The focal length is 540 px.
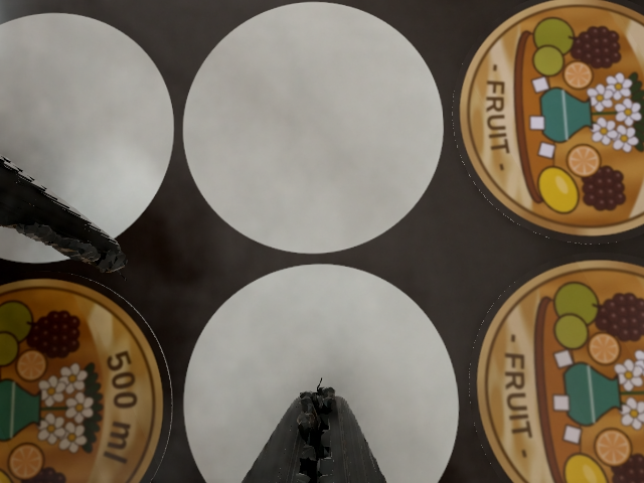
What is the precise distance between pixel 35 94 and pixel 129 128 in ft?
0.08

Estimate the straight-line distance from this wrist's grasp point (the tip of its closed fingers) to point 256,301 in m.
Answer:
0.04

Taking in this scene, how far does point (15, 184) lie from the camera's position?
2.96 inches

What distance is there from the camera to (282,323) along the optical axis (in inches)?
5.01

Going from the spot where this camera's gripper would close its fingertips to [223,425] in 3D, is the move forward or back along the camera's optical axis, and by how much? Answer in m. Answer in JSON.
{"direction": "forward", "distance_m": 0.027}

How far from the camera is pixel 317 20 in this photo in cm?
13.6

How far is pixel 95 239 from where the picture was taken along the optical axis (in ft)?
0.29

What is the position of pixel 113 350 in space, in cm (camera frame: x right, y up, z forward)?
(-4.8, -2.5, 12.6)

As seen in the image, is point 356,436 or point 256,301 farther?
point 256,301

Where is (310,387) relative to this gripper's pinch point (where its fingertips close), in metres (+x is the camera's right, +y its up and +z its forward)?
(-0.002, -0.002, 0.028)

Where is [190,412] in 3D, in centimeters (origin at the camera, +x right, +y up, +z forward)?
(-3.0, -3.9, 12.5)

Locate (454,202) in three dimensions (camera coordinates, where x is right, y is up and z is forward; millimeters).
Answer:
(32, 9, 130)

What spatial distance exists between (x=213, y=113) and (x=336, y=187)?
0.117 feet

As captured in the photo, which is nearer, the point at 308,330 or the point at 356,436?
the point at 356,436

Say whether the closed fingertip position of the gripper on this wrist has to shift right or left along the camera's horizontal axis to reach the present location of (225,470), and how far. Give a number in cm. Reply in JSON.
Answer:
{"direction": "left", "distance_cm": 2.1}

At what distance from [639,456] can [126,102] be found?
0.477 ft

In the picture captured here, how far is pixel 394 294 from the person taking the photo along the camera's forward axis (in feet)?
0.42

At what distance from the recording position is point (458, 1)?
13.6 centimetres

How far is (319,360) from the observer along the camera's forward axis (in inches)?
4.96

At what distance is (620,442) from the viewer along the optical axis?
0.12 meters

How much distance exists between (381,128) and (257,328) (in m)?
0.06

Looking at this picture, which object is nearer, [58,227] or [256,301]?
[58,227]

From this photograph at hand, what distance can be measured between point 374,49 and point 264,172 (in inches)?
1.62

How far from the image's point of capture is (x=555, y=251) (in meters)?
0.13

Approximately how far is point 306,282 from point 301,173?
0.086ft
